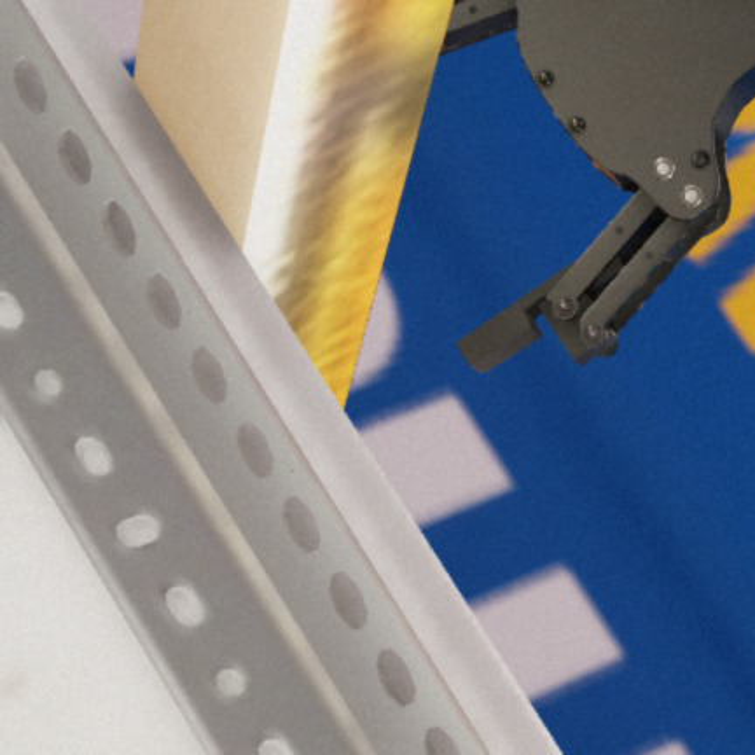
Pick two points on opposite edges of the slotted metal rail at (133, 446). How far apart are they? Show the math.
Physical size ≈ 5.1 cm
Edge pixels: (52, 497), (253, 372)
Size in the image = √((253 − 52)² + (497 − 372)²) = 237 px
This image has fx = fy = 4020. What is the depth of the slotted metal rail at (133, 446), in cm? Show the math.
Depth = focal length × physical size ÷ size in the image = 4020 × 5.1 ÷ 237 = 86.5 cm
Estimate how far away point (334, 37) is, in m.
0.832
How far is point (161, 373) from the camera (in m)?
0.869
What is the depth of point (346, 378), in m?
1.031
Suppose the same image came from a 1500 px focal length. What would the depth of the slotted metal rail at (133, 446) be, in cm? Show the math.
Depth = focal length × physical size ÷ size in the image = 1500 × 5.1 ÷ 237 = 32.3 cm
